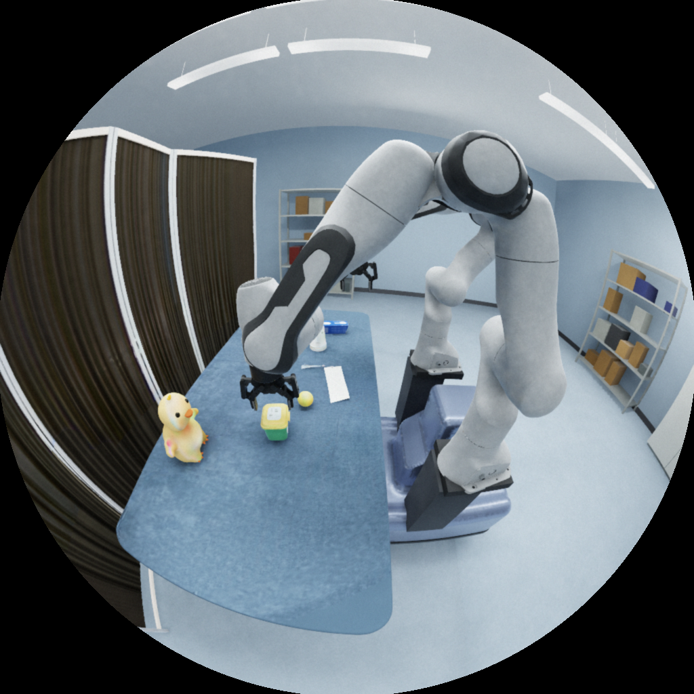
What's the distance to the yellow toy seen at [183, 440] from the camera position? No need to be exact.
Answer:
approximately 48 centimetres
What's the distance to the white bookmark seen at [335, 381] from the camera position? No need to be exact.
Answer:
approximately 86 centimetres
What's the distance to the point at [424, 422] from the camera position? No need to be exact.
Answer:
approximately 86 centimetres
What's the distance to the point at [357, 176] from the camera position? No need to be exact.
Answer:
approximately 27 centimetres
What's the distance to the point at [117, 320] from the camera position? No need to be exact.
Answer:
approximately 57 centimetres
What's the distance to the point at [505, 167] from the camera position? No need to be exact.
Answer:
approximately 16 centimetres
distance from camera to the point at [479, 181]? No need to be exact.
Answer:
approximately 18 centimetres
